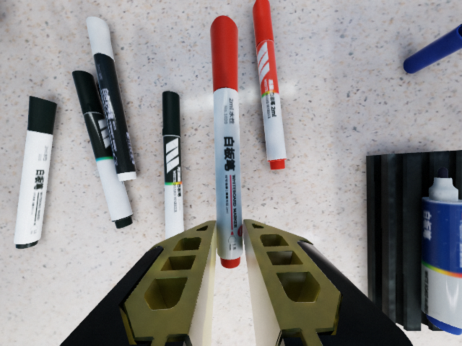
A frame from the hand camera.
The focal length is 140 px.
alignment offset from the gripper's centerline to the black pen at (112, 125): left: 4 inches / up: 2 inches
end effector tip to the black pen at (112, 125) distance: 5 inches
